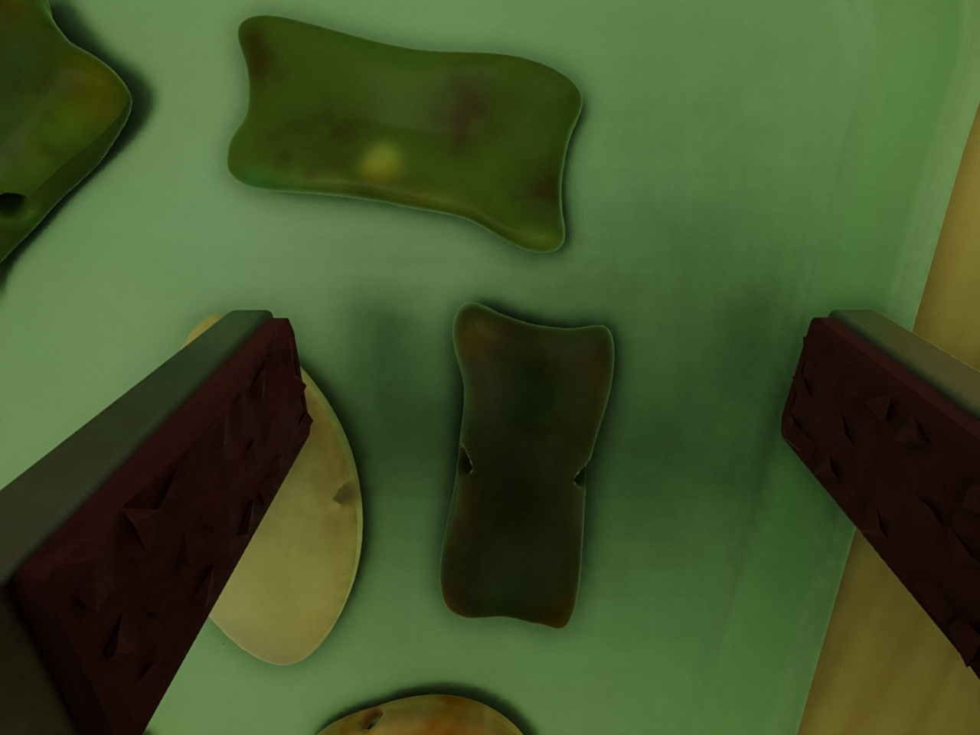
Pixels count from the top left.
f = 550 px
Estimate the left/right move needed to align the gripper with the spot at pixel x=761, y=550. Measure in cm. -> 4.3 centimetres to the right.
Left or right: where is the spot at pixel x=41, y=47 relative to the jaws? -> Left.
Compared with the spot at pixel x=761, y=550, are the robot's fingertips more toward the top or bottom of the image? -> Top.
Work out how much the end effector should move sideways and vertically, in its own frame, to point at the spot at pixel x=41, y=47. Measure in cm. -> 7.7 centimetres to the left, 3.8 centimetres up.
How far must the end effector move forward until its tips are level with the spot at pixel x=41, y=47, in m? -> 0.035 metres.
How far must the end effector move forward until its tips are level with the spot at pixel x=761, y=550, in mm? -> 15 millimetres.
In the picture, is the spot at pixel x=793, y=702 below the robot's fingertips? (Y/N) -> Y.
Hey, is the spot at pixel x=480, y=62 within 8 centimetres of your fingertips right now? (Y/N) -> Y.
